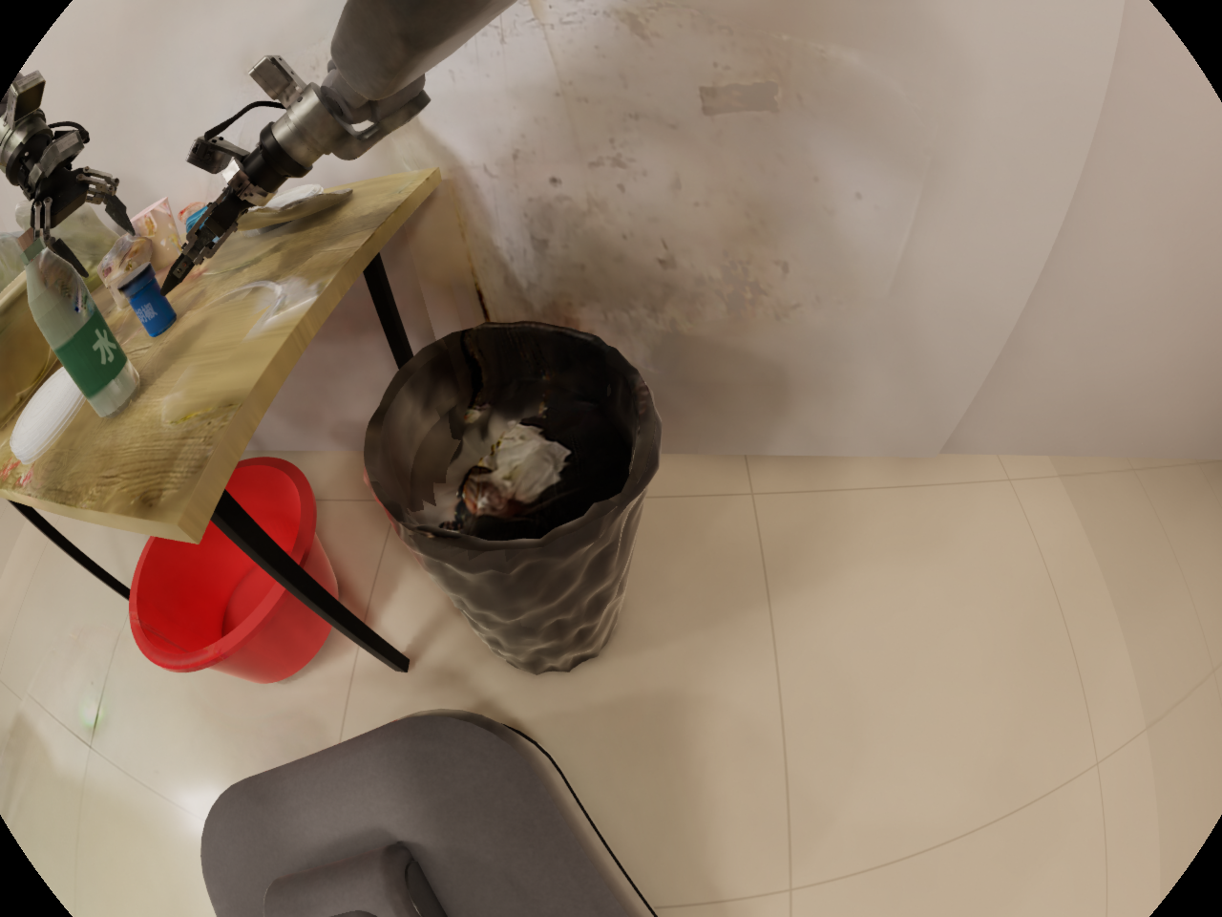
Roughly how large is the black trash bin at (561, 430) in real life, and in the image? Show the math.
True size ≈ 35.8 cm
Opposite edges: (363, 450), (639, 524)
Size in the image = √((639 − 363)² + (524 − 450)²) = 286 px
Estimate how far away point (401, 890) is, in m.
0.32
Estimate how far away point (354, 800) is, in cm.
42.4
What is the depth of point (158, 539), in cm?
66.7
